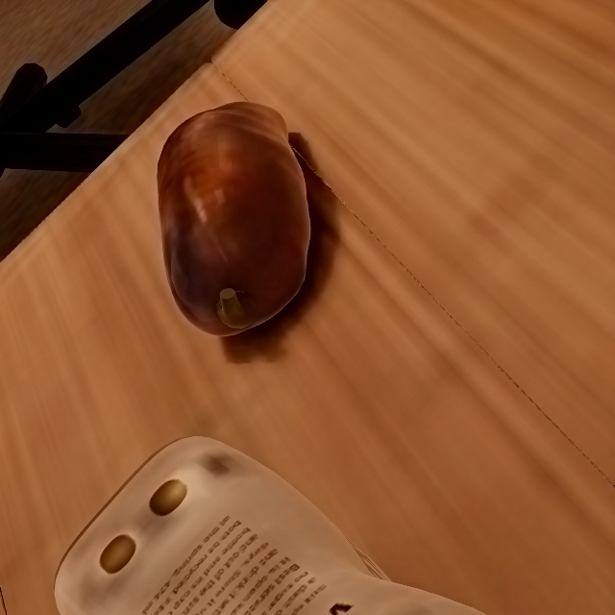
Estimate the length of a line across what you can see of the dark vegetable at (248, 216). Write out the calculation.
Actual span ≈ 4.5 cm
Endpoints: (160, 228), (308, 209)
Span in pixels = sqrt((308 - 160)^2 + (228 - 209)^2) = 149 px
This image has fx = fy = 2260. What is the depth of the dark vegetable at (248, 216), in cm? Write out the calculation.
Distance from the camera = focal length * actual span / span in pixels = 2260 * 4.5 / 149 = 68.3 cm
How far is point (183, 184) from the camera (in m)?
0.678
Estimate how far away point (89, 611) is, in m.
0.479
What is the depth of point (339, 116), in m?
0.758
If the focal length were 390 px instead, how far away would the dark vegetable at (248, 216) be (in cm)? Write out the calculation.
Distance from the camera = focal length * actual span / span in pixels = 390 * 4.5 / 149 = 11.8 cm
